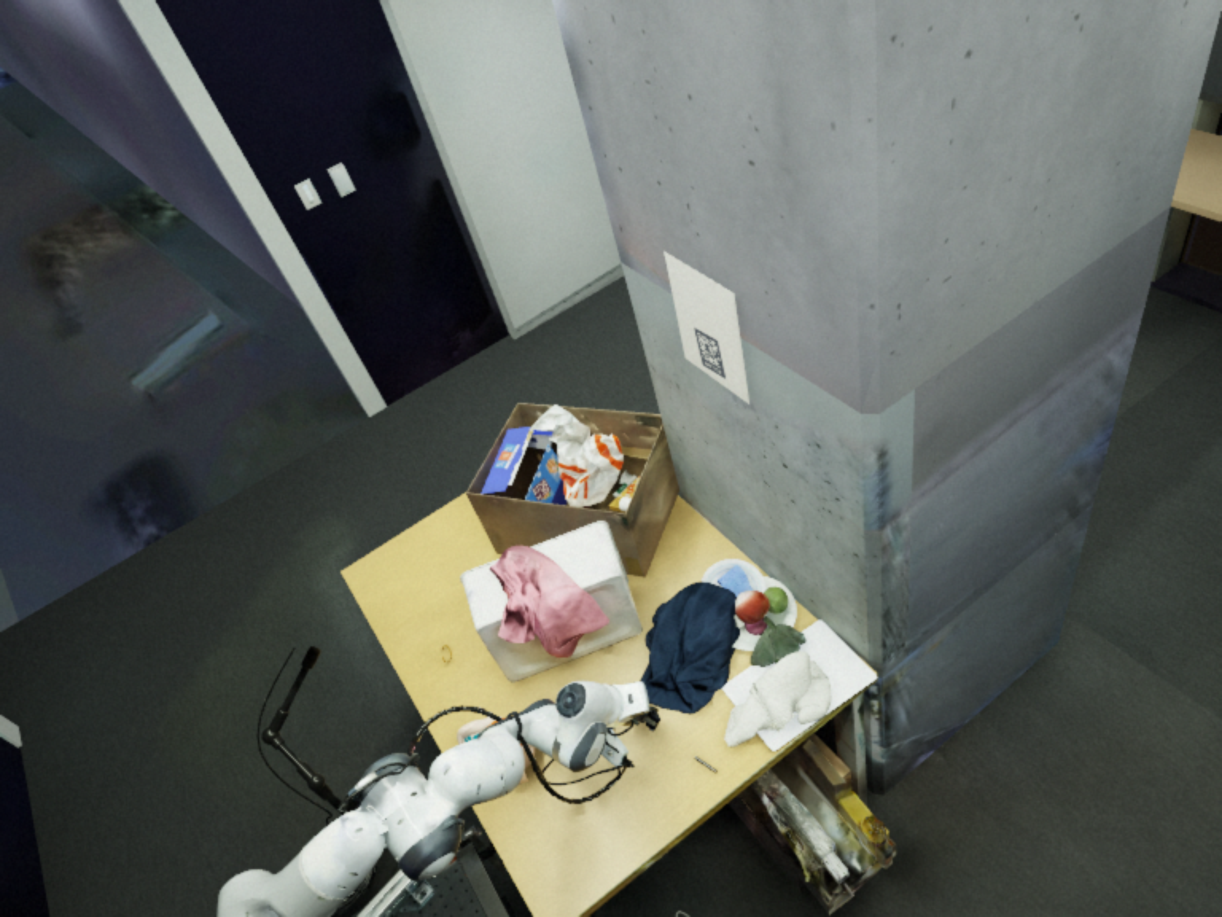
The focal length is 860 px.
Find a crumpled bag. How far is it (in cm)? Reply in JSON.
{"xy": [581, 462], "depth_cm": 238.9}
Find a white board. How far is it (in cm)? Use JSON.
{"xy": [850, 678], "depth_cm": 195.5}
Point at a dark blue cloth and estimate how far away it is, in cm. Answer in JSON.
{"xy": [702, 608], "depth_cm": 209.3}
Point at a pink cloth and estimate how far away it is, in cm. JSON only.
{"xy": [556, 600], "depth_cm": 195.5}
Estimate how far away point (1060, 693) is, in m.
2.564
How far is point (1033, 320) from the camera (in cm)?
153.7
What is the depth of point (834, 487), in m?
1.643
